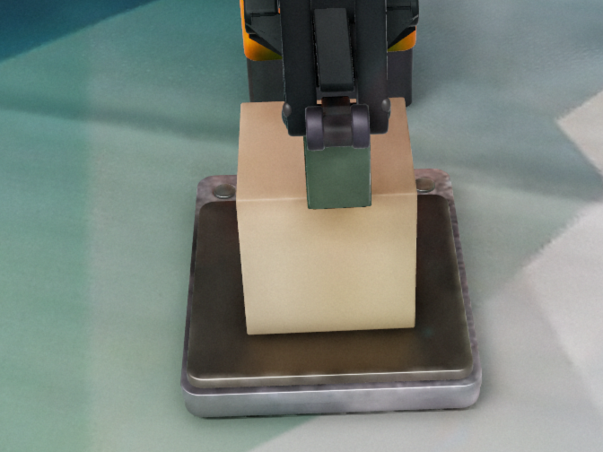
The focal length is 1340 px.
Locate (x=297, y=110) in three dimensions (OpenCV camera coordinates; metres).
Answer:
(-0.001, -0.032, 0.368)

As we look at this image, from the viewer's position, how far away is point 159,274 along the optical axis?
537 mm

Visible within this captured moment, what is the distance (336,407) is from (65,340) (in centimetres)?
11.1

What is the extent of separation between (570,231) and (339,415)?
0.450 feet

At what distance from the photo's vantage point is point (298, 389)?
46.5 cm

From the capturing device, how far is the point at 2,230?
0.56 m

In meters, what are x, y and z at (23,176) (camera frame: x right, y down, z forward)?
(-0.122, -0.022, 0.592)

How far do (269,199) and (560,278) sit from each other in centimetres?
14.4

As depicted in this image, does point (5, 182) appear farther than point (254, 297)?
Yes

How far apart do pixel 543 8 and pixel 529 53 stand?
0.146ft

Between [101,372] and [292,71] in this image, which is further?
[101,372]

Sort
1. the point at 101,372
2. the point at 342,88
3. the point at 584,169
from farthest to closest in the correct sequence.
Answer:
the point at 584,169, the point at 101,372, the point at 342,88

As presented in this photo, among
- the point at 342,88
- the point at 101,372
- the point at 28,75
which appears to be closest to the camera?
the point at 342,88

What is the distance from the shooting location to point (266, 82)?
0.60m

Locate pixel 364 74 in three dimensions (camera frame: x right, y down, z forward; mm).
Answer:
(17, -41, 365)

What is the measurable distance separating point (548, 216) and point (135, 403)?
19.0 cm

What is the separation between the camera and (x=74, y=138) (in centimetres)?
61.2

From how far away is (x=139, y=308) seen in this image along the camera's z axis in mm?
522

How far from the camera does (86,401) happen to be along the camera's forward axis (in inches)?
19.09

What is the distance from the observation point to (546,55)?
65.1cm

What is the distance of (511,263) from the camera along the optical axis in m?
0.53

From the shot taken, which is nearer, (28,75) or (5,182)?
(5,182)

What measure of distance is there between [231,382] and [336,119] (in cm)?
13.6
